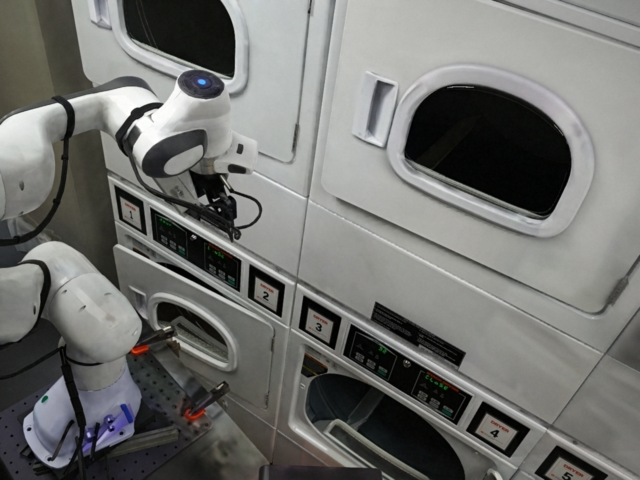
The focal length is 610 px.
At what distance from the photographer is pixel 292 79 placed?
3.910 feet

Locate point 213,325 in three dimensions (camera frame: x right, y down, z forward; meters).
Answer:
(-0.324, 0.262, 1.855)

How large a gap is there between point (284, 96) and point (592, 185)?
60.3cm

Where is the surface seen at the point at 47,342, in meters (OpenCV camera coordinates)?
(-0.623, 0.233, 1.386)

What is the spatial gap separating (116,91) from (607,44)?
28.03 inches

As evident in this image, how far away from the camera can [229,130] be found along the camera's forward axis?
1.01 metres

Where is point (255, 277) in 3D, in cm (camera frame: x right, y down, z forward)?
(-17.5, 10.1, 164.5)

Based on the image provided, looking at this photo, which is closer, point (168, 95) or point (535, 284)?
point (535, 284)

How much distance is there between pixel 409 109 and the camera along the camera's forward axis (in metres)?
1.05

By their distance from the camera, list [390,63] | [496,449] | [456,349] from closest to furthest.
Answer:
1. [390,63]
2. [456,349]
3. [496,449]

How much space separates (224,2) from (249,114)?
0.23 m

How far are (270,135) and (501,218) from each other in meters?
0.52

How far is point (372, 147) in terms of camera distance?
1144 mm

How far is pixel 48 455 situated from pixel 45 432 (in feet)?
0.18

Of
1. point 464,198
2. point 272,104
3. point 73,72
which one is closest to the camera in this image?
point 464,198

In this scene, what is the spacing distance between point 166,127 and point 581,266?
2.411 ft

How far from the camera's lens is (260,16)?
114.3 centimetres

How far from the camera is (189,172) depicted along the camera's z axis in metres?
1.05

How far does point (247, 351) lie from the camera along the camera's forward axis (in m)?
1.87

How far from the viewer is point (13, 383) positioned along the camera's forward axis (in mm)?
1305

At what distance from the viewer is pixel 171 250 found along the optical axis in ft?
5.95

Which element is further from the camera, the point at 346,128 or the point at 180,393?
the point at 180,393

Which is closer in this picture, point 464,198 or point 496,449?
point 464,198
